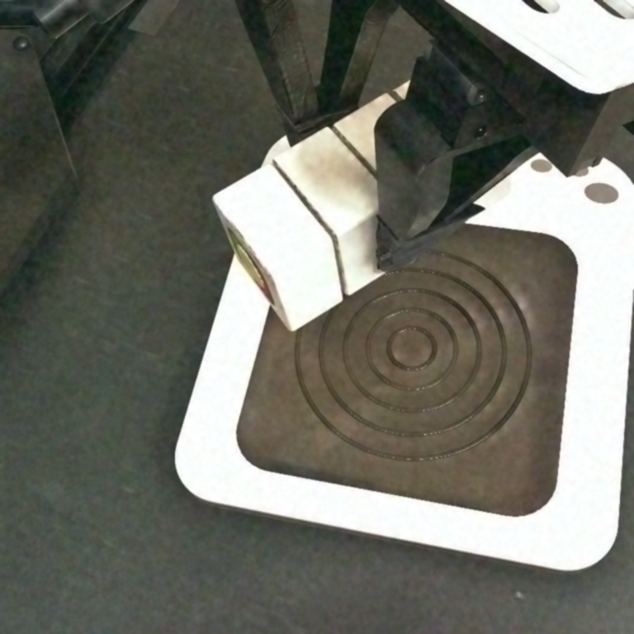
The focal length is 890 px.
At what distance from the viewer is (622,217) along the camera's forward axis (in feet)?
1.13

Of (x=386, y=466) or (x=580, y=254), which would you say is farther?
(x=580, y=254)

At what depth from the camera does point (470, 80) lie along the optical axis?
7.61 inches

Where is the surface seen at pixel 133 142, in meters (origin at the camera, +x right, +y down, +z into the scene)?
(-0.089, -0.084, 0.429)

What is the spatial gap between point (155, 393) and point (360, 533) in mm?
111

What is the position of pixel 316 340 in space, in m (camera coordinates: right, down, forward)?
(0.000, 0.009, 0.332)

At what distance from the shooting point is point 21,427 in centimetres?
36.4

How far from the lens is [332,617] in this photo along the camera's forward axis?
0.32 metres

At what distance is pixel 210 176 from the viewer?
0.41 meters

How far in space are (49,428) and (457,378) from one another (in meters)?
0.17

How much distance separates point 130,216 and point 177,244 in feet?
0.09

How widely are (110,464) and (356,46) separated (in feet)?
0.62

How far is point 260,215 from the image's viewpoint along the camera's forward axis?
0.870 ft

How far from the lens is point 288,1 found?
243 millimetres

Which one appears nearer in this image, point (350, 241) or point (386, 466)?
point (350, 241)

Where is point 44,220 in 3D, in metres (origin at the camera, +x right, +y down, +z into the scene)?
(-0.113, -0.040, 0.369)

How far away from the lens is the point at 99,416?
36.3 centimetres

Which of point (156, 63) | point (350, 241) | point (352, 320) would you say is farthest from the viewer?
point (156, 63)

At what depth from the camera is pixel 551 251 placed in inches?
13.43

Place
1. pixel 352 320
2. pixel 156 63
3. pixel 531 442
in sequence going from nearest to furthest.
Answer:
pixel 531 442 < pixel 352 320 < pixel 156 63

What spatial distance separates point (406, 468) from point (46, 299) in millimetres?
183

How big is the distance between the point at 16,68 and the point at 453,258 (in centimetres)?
21.9
